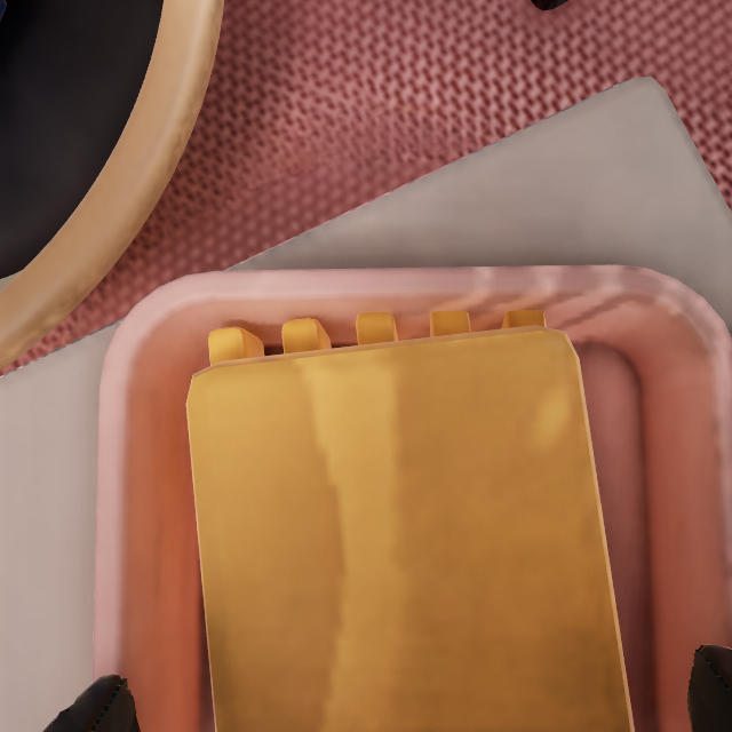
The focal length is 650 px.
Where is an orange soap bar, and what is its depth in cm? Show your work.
Pixel: (444, 514)
Edges: (199, 549), (602, 512)
Size in the image = sqrt((602 - 199)^2 + (549 - 512)^2) = 405 px
Actual size: about 6.4 cm
Depth = focal length * actual size / size in the image = 650 * 6.4 / 405 = 10.3 cm
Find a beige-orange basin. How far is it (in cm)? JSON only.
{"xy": [89, 233], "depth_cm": 22.7}
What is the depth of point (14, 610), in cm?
13.3
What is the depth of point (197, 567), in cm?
12.9
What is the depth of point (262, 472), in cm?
10.3
